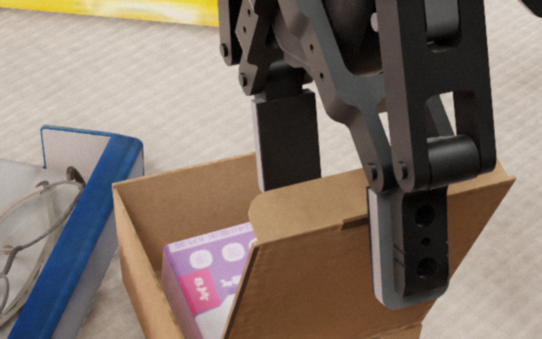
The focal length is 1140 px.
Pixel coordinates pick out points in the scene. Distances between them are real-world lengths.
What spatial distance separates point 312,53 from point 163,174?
0.607 feet

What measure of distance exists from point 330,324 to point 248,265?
0.083 metres

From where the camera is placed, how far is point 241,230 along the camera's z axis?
484 mm

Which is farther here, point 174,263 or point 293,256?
point 174,263

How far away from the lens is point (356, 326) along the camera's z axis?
0.411m

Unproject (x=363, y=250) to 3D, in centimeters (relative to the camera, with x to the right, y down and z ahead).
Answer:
(2.8, 2.5, 34.6)

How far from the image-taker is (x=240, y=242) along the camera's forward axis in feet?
1.569

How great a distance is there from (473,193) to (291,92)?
88 mm

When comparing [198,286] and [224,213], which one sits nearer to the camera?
[198,286]

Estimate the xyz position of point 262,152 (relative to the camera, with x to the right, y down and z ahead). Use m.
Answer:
(-0.003, -0.006, 0.402)

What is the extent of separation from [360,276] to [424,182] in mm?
82

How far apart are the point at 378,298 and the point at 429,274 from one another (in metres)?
0.017

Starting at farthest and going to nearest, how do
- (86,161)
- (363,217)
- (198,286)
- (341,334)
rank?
(86,161) → (198,286) → (341,334) → (363,217)

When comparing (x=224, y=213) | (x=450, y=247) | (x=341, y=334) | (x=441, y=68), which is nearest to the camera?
(x=441, y=68)

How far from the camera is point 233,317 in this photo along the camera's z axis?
355mm

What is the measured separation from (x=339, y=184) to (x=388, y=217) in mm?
19

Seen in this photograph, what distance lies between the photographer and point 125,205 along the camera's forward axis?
0.495m

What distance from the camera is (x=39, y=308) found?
18.33 inches

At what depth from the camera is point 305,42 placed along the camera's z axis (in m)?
0.324

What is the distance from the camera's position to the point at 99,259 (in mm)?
509

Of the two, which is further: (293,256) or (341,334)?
(341,334)

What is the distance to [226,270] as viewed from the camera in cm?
46.6

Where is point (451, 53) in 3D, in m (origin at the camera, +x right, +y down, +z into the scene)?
(0.045, -0.029, 0.284)
